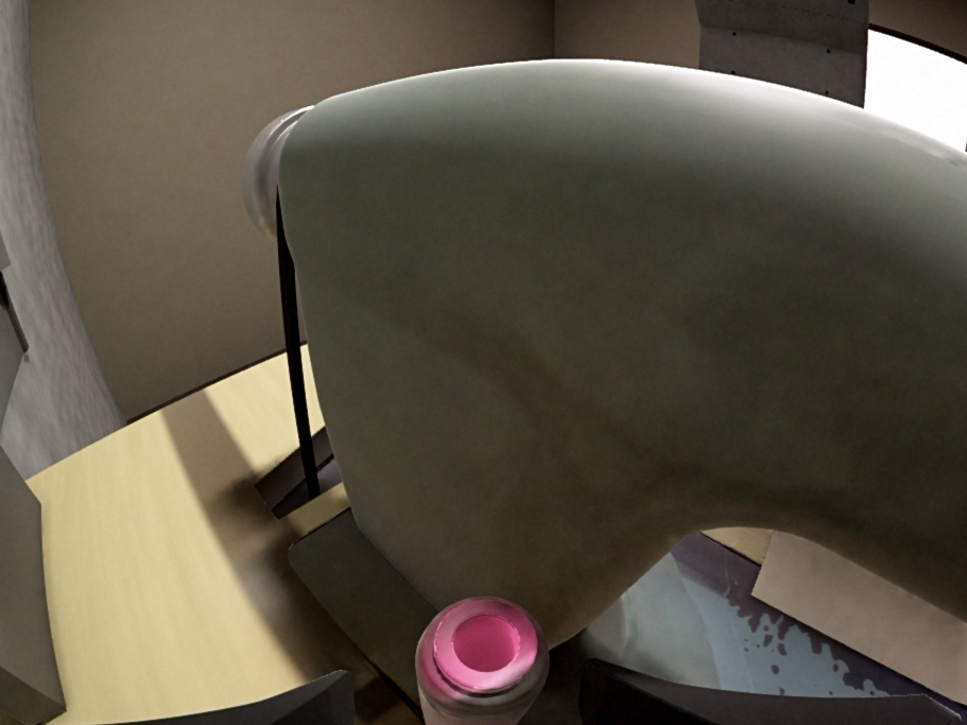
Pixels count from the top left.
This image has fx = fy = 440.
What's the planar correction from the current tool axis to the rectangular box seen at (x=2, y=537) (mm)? left: 279 mm / down: 19 mm
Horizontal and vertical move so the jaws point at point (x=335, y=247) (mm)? left: 42 mm / up: 117 mm
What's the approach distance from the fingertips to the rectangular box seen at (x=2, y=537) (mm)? 68 mm
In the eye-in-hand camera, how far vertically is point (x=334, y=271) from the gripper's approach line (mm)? up: 112 mm
